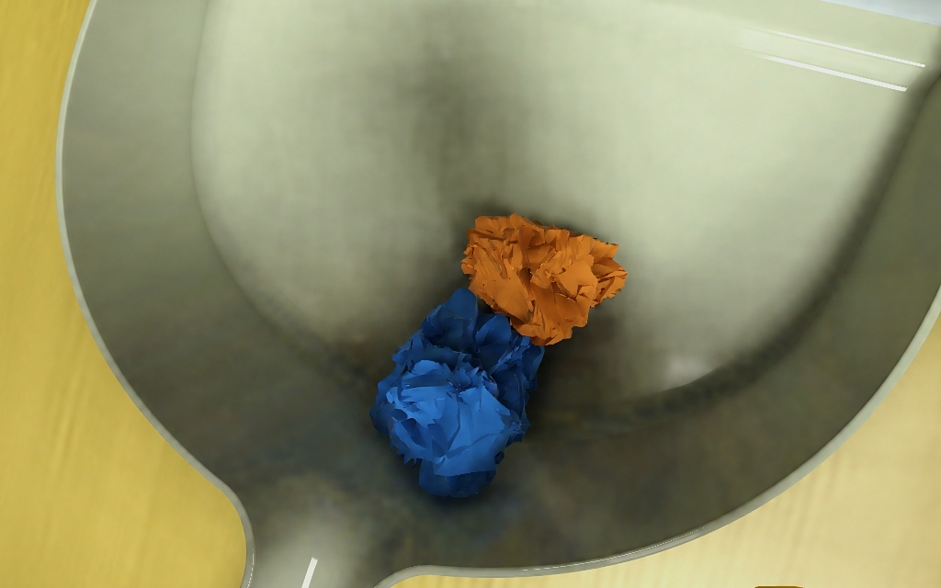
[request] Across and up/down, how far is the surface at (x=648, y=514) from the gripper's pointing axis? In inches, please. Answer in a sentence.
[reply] The sideways and vertical offset from the gripper's axis to the surface at (x=648, y=514) is 1.3in right and 0.9in down.
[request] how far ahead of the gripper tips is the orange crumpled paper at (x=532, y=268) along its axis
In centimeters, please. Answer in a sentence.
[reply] The gripper's remaining advance to be level with the orange crumpled paper at (x=532, y=268) is 8.8cm.
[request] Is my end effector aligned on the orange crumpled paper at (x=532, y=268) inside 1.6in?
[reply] yes
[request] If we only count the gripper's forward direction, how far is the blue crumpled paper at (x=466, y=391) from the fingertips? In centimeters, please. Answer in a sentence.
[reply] Counting only the direction the gripper points, the blue crumpled paper at (x=466, y=391) is ahead of the jaw tips by 6.7cm.
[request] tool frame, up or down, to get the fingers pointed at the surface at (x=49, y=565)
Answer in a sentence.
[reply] In the tool frame, pointing straight at the surface at (x=49, y=565) requires the gripper to move down.
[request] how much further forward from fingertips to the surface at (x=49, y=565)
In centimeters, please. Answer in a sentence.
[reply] Along the gripper's pointing direction, the surface at (x=49, y=565) lies ahead of the fingertips by 11.0cm.
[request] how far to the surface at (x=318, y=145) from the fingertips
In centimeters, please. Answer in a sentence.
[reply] Distance from the claw tips to the surface at (x=318, y=145) is estimated at 15.3cm.
